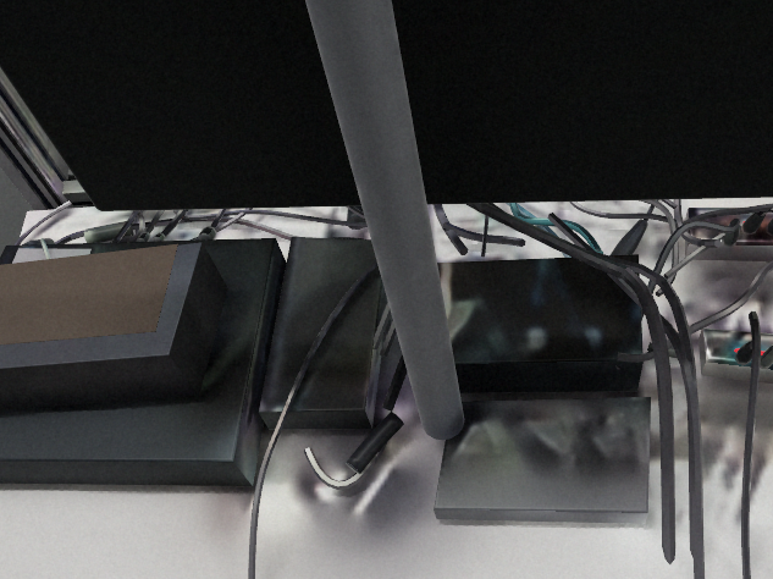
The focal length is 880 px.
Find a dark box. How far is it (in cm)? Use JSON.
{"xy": [148, 342], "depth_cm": 62.5}
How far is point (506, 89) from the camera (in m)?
0.407
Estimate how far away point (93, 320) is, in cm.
64.5
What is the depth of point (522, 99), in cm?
41.1
